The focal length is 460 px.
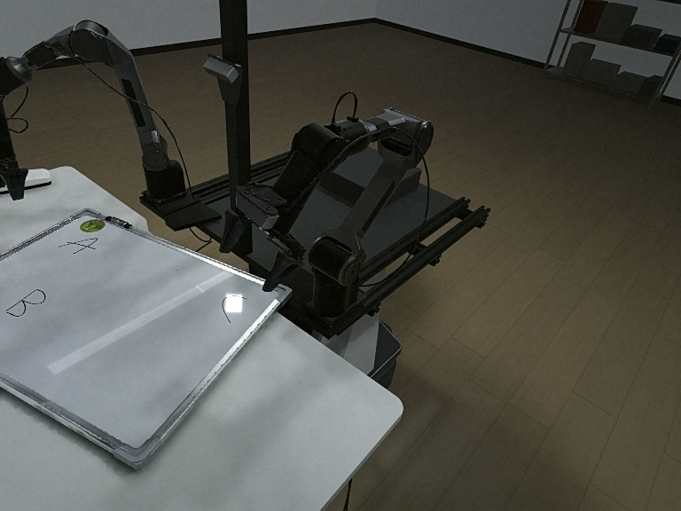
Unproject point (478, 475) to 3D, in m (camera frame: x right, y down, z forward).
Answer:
(0.456, 0.726, 1.538)

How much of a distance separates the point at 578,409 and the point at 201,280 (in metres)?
1.543

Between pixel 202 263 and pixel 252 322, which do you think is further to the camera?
pixel 202 263

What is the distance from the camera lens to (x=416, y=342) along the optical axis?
1.981 m

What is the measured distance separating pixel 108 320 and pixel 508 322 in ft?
5.755

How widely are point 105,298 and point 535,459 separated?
1.461m

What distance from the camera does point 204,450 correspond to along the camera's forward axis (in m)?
0.715

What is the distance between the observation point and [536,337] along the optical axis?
207.7cm

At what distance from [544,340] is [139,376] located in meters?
1.796

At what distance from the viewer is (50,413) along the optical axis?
722mm

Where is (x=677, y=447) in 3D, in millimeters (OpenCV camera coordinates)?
(1227, 700, 1694)

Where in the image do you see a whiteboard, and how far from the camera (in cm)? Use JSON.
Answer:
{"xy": [135, 324], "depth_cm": 88.4}

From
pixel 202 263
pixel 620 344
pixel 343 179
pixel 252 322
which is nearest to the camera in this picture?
pixel 252 322

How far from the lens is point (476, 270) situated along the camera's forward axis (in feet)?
7.980

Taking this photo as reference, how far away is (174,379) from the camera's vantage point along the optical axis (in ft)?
2.608

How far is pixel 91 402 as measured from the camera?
0.745 metres

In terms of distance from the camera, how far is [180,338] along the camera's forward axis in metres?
0.867

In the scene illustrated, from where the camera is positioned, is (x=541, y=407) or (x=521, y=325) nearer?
(x=541, y=407)
